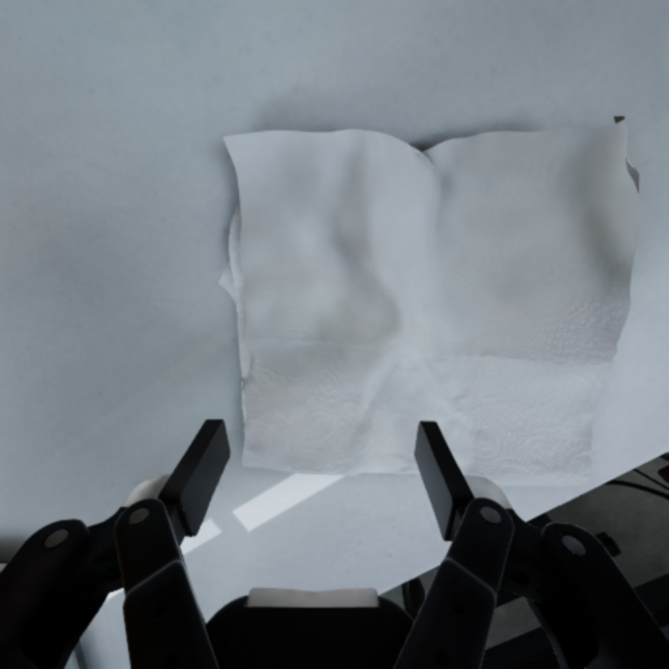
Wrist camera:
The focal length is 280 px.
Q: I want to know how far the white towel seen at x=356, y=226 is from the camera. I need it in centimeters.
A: 14.9 cm
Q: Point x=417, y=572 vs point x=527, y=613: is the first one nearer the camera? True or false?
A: true
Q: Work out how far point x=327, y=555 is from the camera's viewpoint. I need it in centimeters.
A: 22.2 cm
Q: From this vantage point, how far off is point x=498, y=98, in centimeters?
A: 15.8 cm
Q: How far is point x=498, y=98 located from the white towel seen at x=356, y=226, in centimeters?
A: 10.9 cm
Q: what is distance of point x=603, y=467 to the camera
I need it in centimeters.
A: 19.6 cm
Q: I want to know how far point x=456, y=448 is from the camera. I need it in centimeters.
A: 18.1 cm
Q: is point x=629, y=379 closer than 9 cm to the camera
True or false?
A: false
